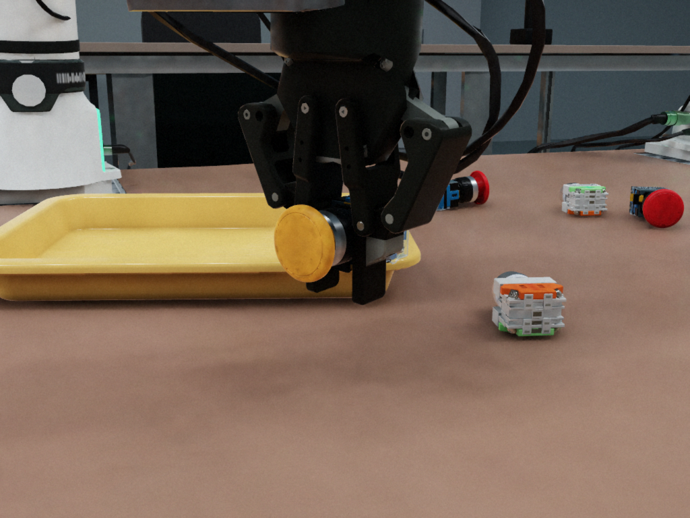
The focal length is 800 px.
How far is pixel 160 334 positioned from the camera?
19.98 inches

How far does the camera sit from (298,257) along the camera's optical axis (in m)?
0.400

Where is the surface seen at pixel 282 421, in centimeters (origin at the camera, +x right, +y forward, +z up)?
(-3.0, 39.1, -8.0)

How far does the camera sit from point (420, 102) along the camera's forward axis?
15.03 inches

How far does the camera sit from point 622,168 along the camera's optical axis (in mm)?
1204

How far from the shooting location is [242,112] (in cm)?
43.9

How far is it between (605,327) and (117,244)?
42.6 centimetres

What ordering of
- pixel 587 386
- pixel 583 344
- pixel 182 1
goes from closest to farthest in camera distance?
pixel 182 1
pixel 587 386
pixel 583 344

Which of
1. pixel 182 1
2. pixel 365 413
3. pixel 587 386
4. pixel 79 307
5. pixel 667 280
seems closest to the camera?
pixel 182 1

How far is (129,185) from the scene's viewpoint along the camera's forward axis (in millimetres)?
1036

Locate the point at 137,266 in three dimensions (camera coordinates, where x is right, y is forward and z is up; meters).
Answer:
(-0.140, 0.541, -0.005)

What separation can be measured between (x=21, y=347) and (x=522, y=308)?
308 millimetres

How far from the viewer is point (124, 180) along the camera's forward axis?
42.18 inches

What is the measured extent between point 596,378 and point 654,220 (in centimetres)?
41.1

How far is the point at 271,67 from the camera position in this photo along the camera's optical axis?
164.2 centimetres

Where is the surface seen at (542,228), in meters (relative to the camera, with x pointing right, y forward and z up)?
(0.199, 0.804, 0.030)

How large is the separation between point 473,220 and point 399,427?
48.1cm

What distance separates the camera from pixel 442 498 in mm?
326

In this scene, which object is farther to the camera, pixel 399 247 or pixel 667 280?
pixel 667 280

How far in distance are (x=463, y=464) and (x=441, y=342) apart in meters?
0.149

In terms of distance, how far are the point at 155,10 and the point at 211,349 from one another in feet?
0.690
